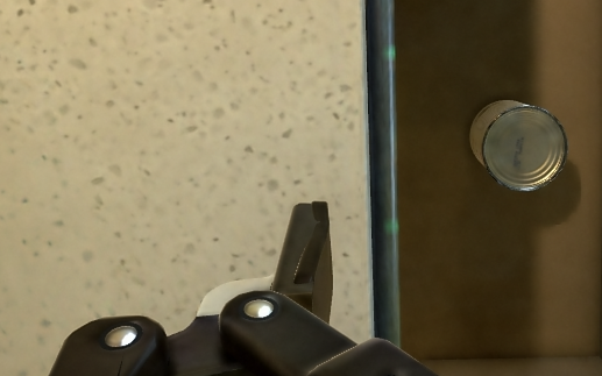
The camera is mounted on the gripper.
- How far does the food can at (517, 163) lie from the point of view of this shot?
[A] 40.6 cm
[B] 65.0 cm
- B
- Pixel (44, 199) and pixel (544, 177): which of them is farther from the lens?
[A] pixel (44, 199)
[B] pixel (544, 177)
- B
- please estimate depth for the drawer at (383, 113)
[A] 17.7 cm
[B] 35.0 cm
- B
- Pixel (380, 299) is how far from the camera?
[A] 17.4 cm
[B] 8.3 cm
[C] 3.9 cm
[D] 36.6 cm
- D
- Estimate depth: pixel (417, 27).
[A] 353.2 cm
[B] 125.2 cm
[C] 210.3 cm
[D] 74.5 cm
- D
- How far away does pixel (204, 197) sit from the point where this was shot?
[A] 124.5 cm
[B] 258.9 cm
[C] 59.9 cm
[D] 28.8 cm
- D
